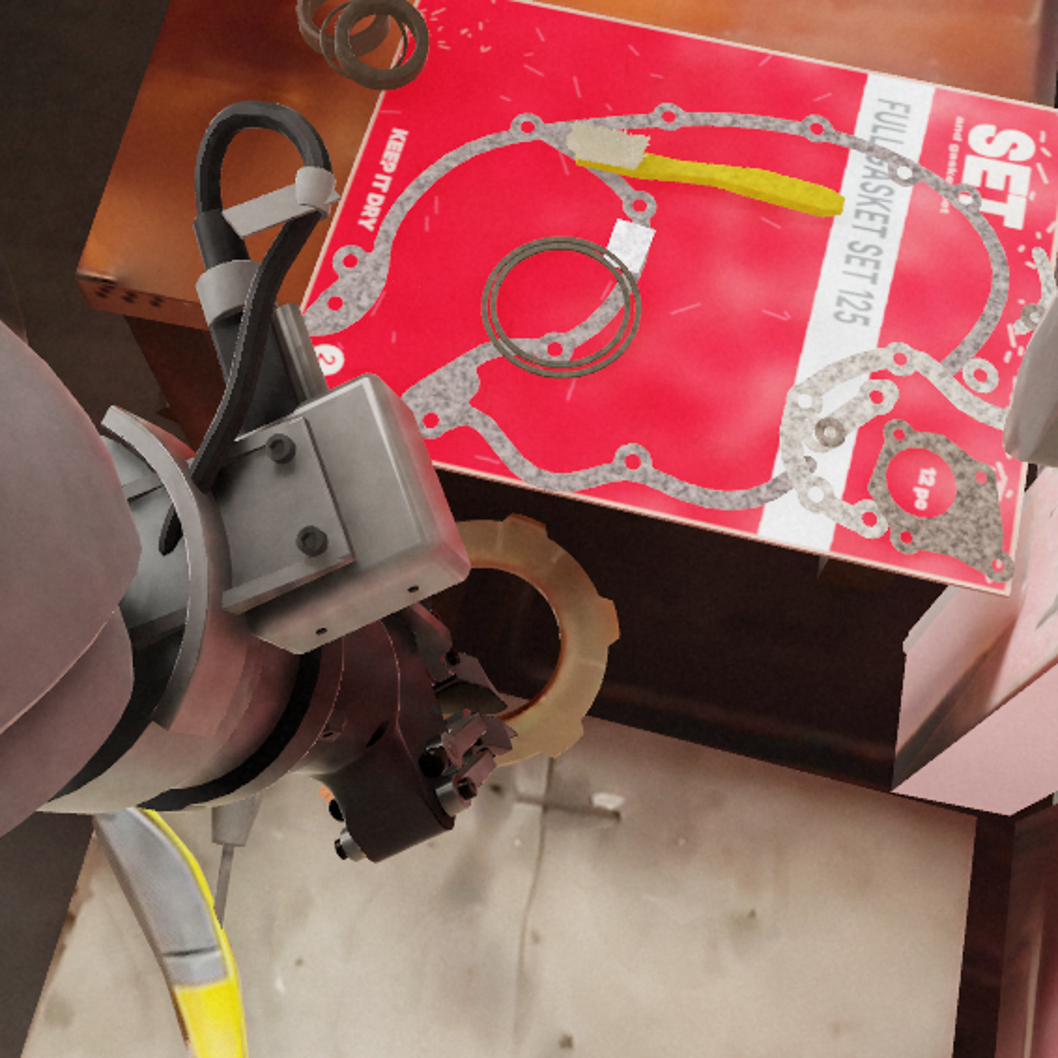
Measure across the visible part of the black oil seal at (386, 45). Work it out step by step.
Actual size ≈ 4.1 cm
Edge pixels: (334, 45), (429, 45)
Size in the image = 429 - 334 = 95 px
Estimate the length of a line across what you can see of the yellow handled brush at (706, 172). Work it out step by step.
Actual size ≈ 12.0 cm
Edge pixels: (568, 140), (844, 204)
Size in the image = √((844 - 568)² + (204 - 140)²) = 283 px
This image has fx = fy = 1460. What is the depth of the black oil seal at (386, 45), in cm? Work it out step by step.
Depth = focal length · actual size / size in the image = 1460 · 4.1 / 95 = 63.0 cm
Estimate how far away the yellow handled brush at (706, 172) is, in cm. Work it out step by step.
Depth = focal length · actual size / size in the image = 1460 · 12.0 / 283 = 61.9 cm
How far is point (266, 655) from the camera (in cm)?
31.0
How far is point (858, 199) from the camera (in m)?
0.627
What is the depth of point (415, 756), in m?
0.397
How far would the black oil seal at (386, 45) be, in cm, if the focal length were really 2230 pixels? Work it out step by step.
Depth = focal length · actual size / size in the image = 2230 · 4.1 / 95 = 96.2 cm
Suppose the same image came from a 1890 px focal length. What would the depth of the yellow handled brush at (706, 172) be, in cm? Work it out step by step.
Depth = focal length · actual size / size in the image = 1890 · 12.0 / 283 = 80.1 cm
